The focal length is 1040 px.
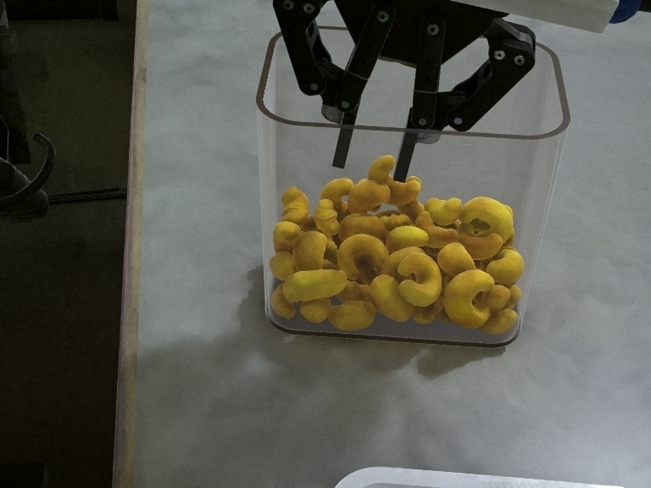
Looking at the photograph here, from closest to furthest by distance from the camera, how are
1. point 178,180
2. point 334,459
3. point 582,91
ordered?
1. point 334,459
2. point 178,180
3. point 582,91

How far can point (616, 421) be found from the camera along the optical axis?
56.0 cm

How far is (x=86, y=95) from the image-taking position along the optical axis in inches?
87.10

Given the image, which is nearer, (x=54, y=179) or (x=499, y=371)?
(x=499, y=371)

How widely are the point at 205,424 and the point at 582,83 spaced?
1.477 feet

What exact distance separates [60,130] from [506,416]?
1.71 m

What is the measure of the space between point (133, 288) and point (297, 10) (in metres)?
0.21

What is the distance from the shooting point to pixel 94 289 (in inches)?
68.64

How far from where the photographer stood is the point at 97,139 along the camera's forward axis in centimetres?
208.6

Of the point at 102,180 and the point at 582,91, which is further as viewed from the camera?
the point at 102,180

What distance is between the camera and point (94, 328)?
1.67 metres

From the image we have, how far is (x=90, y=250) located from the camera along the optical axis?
1821mm

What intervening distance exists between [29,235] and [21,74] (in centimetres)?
56.7

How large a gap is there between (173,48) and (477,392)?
43.1 centimetres

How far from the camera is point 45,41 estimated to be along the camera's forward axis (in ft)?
7.83

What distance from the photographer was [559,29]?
902 millimetres

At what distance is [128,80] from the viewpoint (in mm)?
2262

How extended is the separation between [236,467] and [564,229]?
11.24 inches

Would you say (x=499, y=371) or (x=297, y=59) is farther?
(x=499, y=371)

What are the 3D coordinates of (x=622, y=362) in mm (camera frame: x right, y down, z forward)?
(170, 68, 594)

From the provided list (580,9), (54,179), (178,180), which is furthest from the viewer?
(54,179)

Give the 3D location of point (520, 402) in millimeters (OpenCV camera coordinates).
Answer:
(107, 87, 569)

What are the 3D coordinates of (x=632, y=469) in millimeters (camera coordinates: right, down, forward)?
(159, 117, 535)
